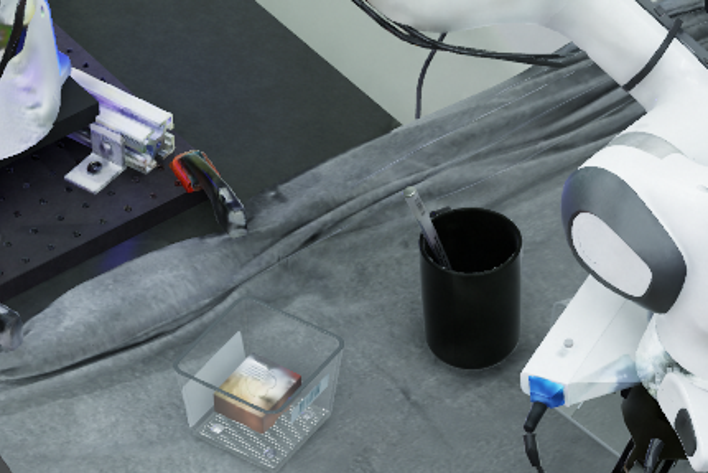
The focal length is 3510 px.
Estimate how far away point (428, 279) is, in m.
2.739
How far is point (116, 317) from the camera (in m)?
2.835
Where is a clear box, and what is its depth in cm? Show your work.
Pixel: (221, 356)
Edges: (187, 348), (329, 415)
Span in pixels = √((329 − 187)² + (415 − 348)²) = 157 px
Real span ≈ 12.6 cm
Distance from the camera = focal length × real span ÷ span in pixels = 3510 × 12.6 ÷ 157 = 281.7 cm
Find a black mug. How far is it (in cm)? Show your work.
Pixel: (491, 294)
Edges: (470, 208), (470, 370)
Span in pixels = 370 − 208 = 162 px
Real span ≈ 12.8 cm
Distance from the camera = focal length × real span ÷ span in pixels = 3510 × 12.8 ÷ 162 = 277.3 cm
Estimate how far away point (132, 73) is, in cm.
308.0
